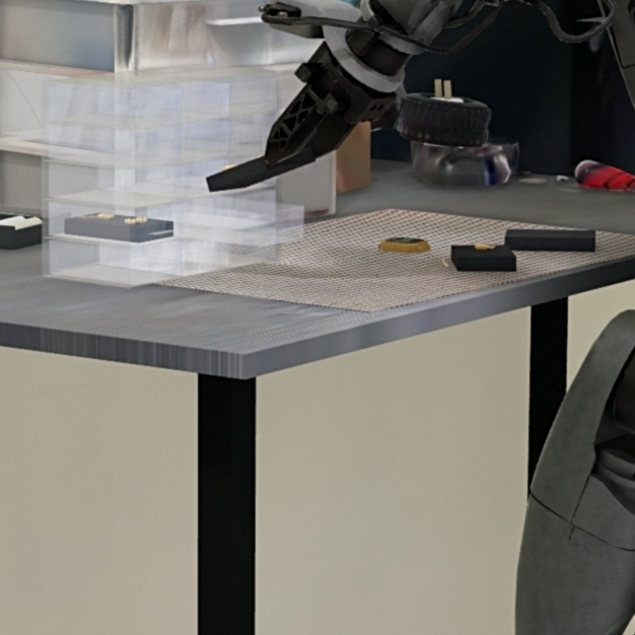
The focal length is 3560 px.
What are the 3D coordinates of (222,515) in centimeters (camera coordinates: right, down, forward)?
(-6.8, 14.2, 254.2)

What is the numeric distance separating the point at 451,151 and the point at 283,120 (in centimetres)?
65.1

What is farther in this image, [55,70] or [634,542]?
[55,70]

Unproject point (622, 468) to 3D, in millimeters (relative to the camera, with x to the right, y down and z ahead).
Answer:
(229, 113, 2668)

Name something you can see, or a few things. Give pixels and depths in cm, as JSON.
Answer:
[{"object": "red toy", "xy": [587, 175], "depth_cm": 331.4}, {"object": "black ribbed disc", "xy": [432, 128], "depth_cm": 331.9}, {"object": "clear plastic organizer", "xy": [99, 216], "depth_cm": 273.1}]

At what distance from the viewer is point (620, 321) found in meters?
2.661

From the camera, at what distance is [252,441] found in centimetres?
254.9

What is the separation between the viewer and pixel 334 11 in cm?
267.8

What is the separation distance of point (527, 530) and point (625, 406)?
137 mm

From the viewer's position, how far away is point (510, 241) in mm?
2933

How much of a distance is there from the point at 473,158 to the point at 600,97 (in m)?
0.147

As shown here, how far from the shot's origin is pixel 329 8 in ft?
8.781

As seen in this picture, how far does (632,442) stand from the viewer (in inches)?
106.44

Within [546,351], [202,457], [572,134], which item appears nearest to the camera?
[202,457]

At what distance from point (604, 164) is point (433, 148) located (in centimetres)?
16.0

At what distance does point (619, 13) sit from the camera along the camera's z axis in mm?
2679

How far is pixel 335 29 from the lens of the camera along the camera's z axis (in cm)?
266.3

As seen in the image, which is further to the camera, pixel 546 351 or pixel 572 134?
pixel 546 351
